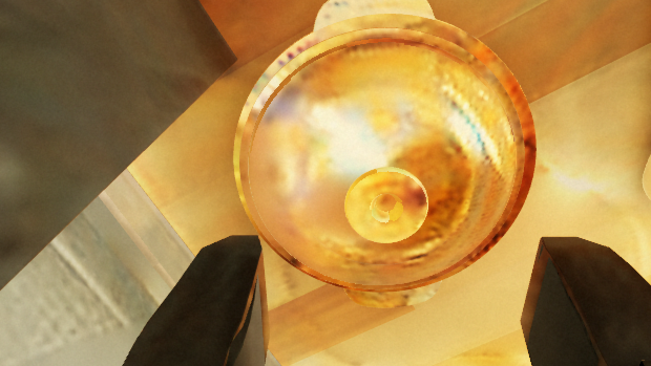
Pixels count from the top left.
From the lens, the orange pot at pixel column 333, row 12 is about 15.6 cm away.
Of the spot at column 454, row 282 and the spot at column 399, row 119, the one in front from the camera's view is the spot at column 399, row 119.
The camera sees the spot at column 540, row 256 at a depth of 11.3 cm.
Between the spot at column 606, row 240 and the spot at column 399, row 156, the one lying at greater depth is the spot at column 606, row 240.
Given the spot at column 198, row 315 and the spot at column 402, row 77, the farther one from the lens is the spot at column 402, row 77.
